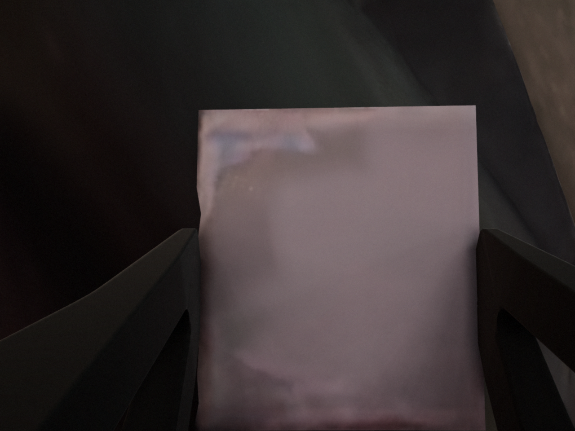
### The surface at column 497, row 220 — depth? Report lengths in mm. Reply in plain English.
The surface at column 497, row 220 appears at a camera distance of 247 mm.

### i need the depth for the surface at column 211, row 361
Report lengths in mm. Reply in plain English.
By my estimate, the surface at column 211, row 361 is 106 mm from the camera.

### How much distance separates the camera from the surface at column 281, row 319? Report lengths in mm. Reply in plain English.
The camera sees the surface at column 281, row 319 at a depth of 106 mm.

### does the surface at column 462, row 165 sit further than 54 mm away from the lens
Yep.

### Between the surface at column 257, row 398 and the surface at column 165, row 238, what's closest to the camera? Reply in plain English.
Looking at the surface at column 257, row 398 and the surface at column 165, row 238, the camera sits closer to the surface at column 257, row 398.

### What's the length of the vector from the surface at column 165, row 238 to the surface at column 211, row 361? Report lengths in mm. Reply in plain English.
The vector from the surface at column 165, row 238 to the surface at column 211, row 361 has a length of 90 mm.

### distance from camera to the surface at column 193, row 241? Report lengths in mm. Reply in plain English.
In camera coordinates, the surface at column 193, row 241 has a depth of 99 mm.

